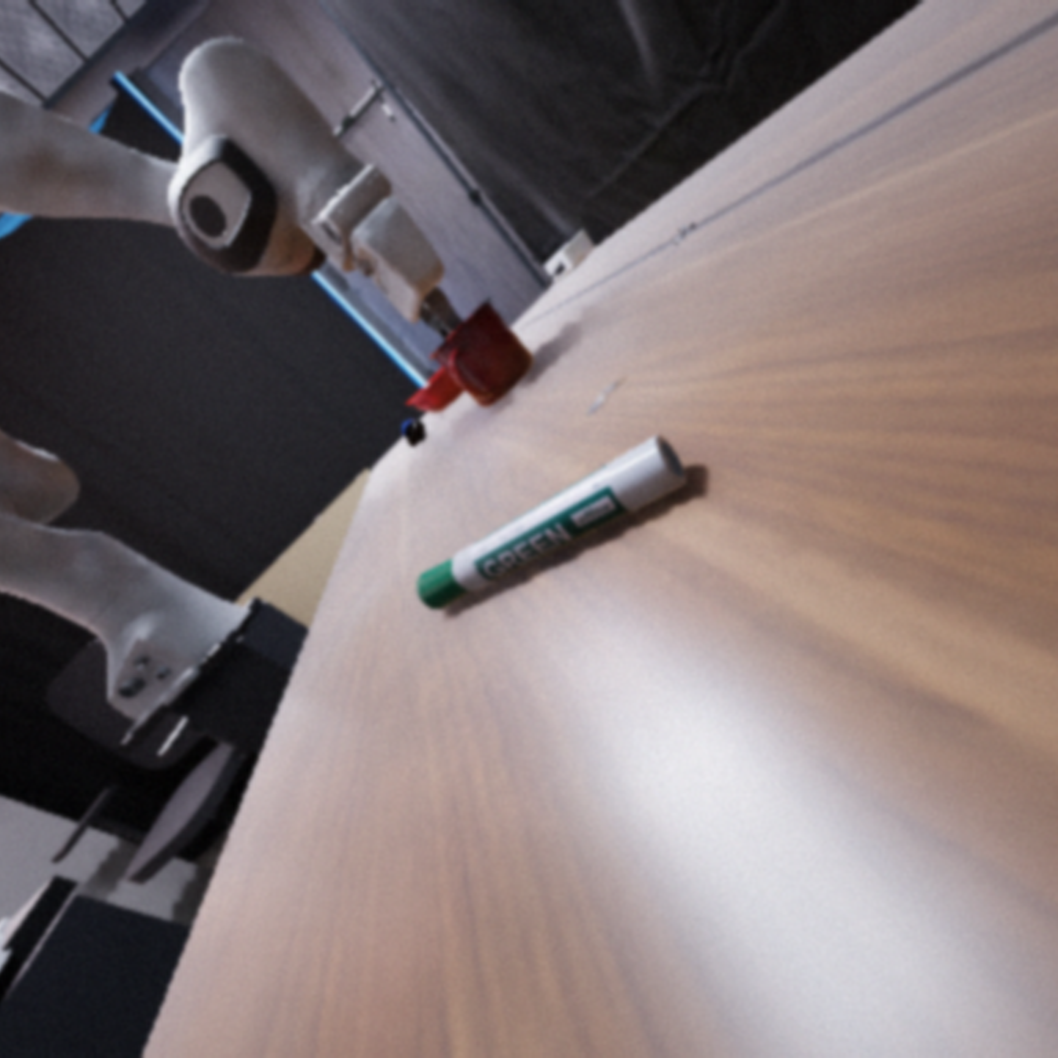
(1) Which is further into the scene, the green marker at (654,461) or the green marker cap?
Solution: The green marker cap.
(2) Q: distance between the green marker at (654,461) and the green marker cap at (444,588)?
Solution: Approximately 10 cm.
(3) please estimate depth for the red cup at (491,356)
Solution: Approximately 46 cm.
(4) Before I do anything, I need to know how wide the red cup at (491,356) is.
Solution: Approximately 8 cm.
